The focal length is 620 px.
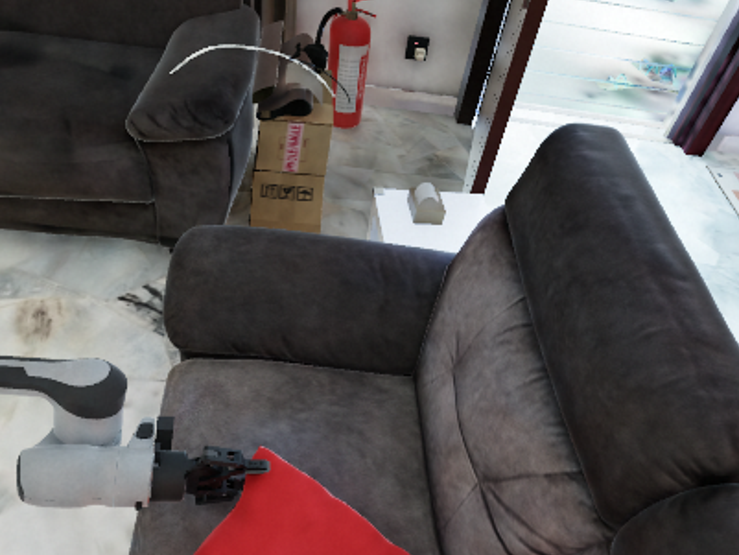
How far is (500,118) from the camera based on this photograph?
69.46 inches

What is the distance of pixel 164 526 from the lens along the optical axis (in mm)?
1000

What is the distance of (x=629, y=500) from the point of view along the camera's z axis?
72.9cm

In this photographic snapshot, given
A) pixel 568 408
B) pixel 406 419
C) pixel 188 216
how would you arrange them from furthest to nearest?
pixel 188 216 → pixel 406 419 → pixel 568 408

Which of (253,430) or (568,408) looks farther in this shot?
(253,430)

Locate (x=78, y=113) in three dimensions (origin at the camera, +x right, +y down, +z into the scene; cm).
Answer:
(-79.6, -44.7, 174.8)

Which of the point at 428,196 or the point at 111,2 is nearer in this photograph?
the point at 428,196

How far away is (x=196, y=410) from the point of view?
1.146m

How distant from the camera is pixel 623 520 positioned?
2.453 feet

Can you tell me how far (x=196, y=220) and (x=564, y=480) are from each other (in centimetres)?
140.5

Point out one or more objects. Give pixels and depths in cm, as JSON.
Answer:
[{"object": "fire extinguisher", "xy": [341, 56], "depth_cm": 244.8}]

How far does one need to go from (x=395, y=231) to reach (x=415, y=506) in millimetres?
856

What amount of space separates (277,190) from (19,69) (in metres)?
0.801

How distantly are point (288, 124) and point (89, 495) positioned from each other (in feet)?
4.180

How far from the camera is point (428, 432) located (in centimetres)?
113.9

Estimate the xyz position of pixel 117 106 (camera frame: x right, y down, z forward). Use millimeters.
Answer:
(-708, -480, 1791)

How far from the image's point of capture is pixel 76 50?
196.7 centimetres

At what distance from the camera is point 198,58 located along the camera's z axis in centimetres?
180.5
